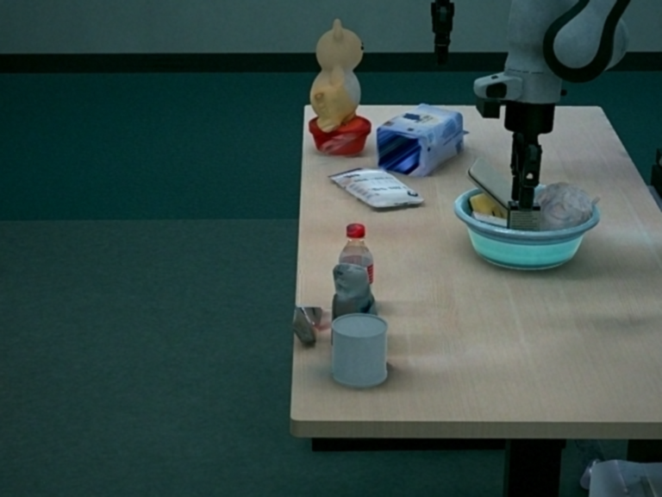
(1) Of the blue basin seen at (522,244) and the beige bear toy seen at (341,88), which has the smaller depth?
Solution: blue basin
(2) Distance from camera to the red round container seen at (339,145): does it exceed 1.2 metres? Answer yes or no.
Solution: Yes.
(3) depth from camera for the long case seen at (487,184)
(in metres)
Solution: 2.48
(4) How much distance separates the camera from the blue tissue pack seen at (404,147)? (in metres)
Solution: 2.81
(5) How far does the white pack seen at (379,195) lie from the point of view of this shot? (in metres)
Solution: 2.66
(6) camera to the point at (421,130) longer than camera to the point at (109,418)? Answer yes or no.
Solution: No.
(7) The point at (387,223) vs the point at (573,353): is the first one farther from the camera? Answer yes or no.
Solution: Yes.
